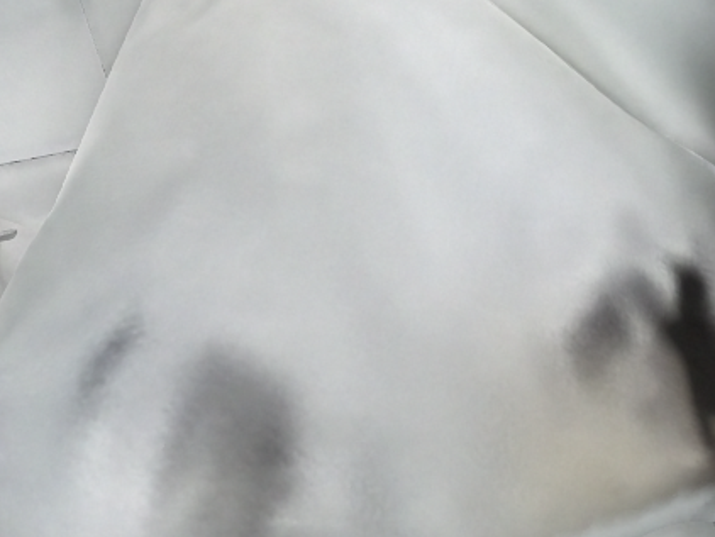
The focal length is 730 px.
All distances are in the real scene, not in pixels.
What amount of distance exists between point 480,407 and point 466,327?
31mm

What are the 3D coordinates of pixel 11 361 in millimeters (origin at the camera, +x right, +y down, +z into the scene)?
(-131, 35, 283)

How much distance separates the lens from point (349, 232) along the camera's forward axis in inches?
11.76

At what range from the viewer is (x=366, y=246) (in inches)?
11.70

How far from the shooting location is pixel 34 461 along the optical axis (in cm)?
27.3

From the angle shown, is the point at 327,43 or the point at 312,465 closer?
the point at 312,465

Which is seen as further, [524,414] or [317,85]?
[317,85]

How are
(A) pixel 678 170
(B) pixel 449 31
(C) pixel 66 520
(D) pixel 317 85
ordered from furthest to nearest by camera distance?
(A) pixel 678 170 > (B) pixel 449 31 > (D) pixel 317 85 > (C) pixel 66 520

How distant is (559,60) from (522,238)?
0.460ft

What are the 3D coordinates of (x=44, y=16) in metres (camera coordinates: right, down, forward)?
(-0.191, -0.155, 0.444)

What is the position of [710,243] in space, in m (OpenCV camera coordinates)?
(0.182, -0.014, 0.373)

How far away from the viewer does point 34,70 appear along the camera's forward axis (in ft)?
1.428

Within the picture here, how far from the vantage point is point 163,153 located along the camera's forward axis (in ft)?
1.066

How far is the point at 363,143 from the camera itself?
12.35 inches

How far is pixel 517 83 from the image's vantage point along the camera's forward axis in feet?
1.208

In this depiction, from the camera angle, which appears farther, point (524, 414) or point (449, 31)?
point (449, 31)

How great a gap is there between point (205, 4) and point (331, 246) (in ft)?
0.574

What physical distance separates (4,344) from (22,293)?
0.030 m

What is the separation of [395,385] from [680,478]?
0.135 meters

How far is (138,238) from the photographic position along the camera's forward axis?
0.304m

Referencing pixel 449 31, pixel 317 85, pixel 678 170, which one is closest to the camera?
pixel 317 85

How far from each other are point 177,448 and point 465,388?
11.0 centimetres

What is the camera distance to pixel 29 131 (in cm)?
42.6
